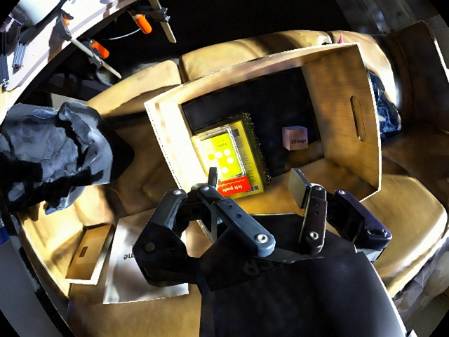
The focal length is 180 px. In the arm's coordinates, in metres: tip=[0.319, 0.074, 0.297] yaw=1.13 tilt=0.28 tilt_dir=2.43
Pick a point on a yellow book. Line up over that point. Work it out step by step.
Yellow book: pixel (257, 182)
Spot straight below the gripper: (225, 151)
Offset right in the picture ≈ 0.091 m
Offset up in the picture ≈ -0.080 m
Picture right, in the arm's axes = (cos(yaw), sin(yaw)) = (cos(1.13), sin(1.13)) = (0.427, 0.904)
Picture up, in the arm's axes = (-sin(yaw), cos(yaw)) = (-0.904, 0.427)
Move = offset right · picture right + offset up · picture up = 0.091 · (0.427, 0.904) + (-0.080) · (-0.904, 0.427) = (0.111, 0.048) m
New position = tip + move = (0.319, 0.074) + (0.111, 0.048) = (0.430, 0.122) m
Length of the move = √(0.111² + 0.048²) = 0.121 m
Already lined up (within 0.02 m)? 0.121 ≥ 0.02, so no
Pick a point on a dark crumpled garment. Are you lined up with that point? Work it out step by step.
Dark crumpled garment: pixel (41, 169)
Spot straight below the gripper: (225, 151)
Offset right in the picture ≈ -0.406 m
Offset up in the picture ≈ -0.019 m
Picture right, in the arm's axes = (cos(yaw), sin(yaw)) = (cos(1.13), sin(1.13)) = (0.427, 0.904)
Picture up, in the arm's axes = (-sin(yaw), cos(yaw)) = (-0.904, 0.427)
Move = offset right · picture right + offset up · picture up = -0.406 · (0.427, 0.904) + (-0.019) · (-0.904, 0.427) = (-0.156, -0.375) m
New position = tip + move = (0.319, 0.074) + (-0.156, -0.375) = (0.163, -0.301) m
Length of the move = √((-0.156)² + (-0.375)²) = 0.406 m
Lined up (within 0.02 m)? 0.406 ≥ 0.02, so no
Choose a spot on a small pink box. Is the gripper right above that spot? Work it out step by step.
Small pink box: pixel (296, 140)
Spot straight below the gripper: (225, 151)
Offset right in the picture ≈ 0.180 m
Offset up in the picture ≈ 0.037 m
Picture right, in the arm's axes = (cos(yaw), sin(yaw)) = (cos(1.13), sin(1.13)) = (0.427, 0.904)
Picture up, in the arm's axes = (-sin(yaw), cos(yaw)) = (-0.904, 0.427)
Move = offset right · picture right + offset up · picture up = 0.180 · (0.427, 0.904) + 0.037 · (-0.904, 0.427) = (0.043, 0.179) m
New position = tip + move = (0.319, 0.074) + (0.043, 0.179) = (0.362, 0.253) m
Length of the move = √(0.043² + 0.179²) = 0.184 m
Lined up (within 0.02 m)? 0.184 ≥ 0.02, so no
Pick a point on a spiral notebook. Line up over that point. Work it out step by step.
Spiral notebook: pixel (249, 129)
Spot straight below the gripper: (225, 151)
Offset right in the picture ≈ 0.063 m
Offset up in the picture ≈ 0.059 m
Picture right, in the arm's axes = (cos(yaw), sin(yaw)) = (cos(1.13), sin(1.13)) = (0.427, 0.904)
Picture up, in the arm's axes = (-sin(yaw), cos(yaw)) = (-0.904, 0.427)
Move = offset right · picture right + offset up · picture up = 0.063 · (0.427, 0.904) + 0.059 · (-0.904, 0.427) = (-0.026, 0.082) m
New position = tip + move = (0.319, 0.074) + (-0.026, 0.082) = (0.293, 0.156) m
Length of the move = √((-0.026)² + 0.082²) = 0.086 m
Already lined up (within 0.02 m)? 0.086 ≥ 0.02, so no
